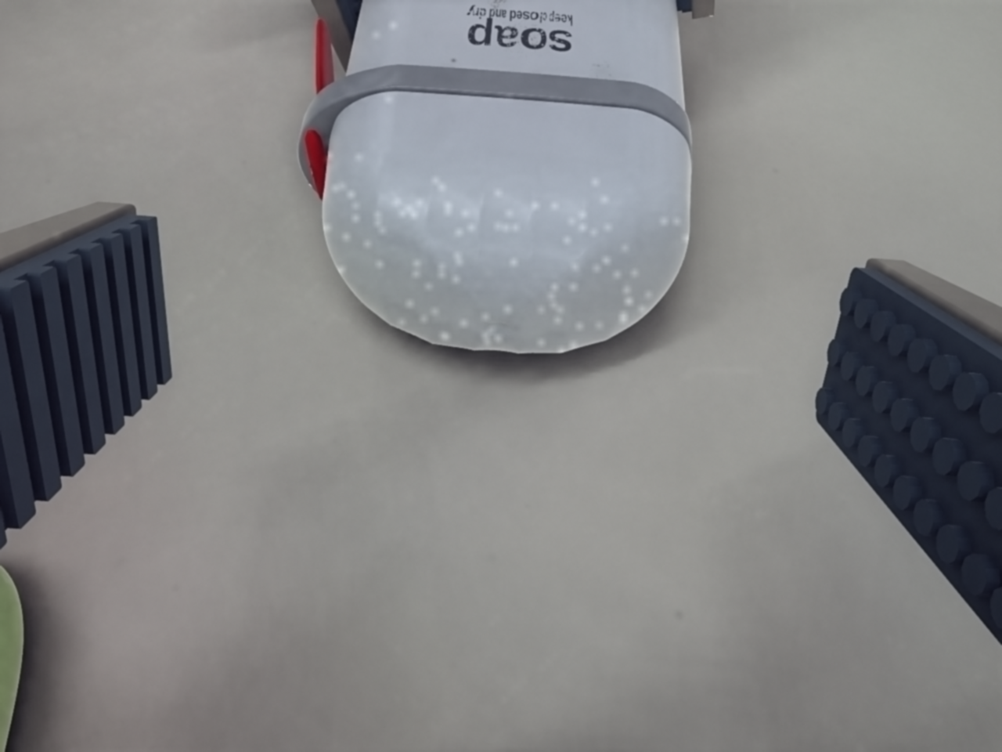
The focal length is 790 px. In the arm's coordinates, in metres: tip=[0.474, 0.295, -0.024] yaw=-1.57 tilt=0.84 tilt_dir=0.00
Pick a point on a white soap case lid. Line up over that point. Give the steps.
White soap case lid: at (479, 202)
Spot straight below the gripper: (485, 442)
Offset right in the picture ≈ -0.004 m
Offset up in the picture ≈ 0.024 m
Picture right, in the arm's axes = (cos(yaw), sin(yaw)) = (cos(-1.57), sin(-1.57)) = (0.001, -1.000)
Picture up, in the arm's axes = (-sin(yaw), cos(yaw)) = (1.000, 0.001)
Move = offset right * picture right + offset up * picture up = -0.004 * (0.001, -1.000) + 0.024 * (1.000, 0.001) = (0.024, 0.004) m
Target = tip + move = (0.474, 0.295) + (0.024, 0.004) = (0.498, 0.299) m
Length of the move = sqrt(0.024^2 + 0.004^2) = 0.024 m
Already lined up (within 0.02 m)? 0.024 >= 0.02, so no
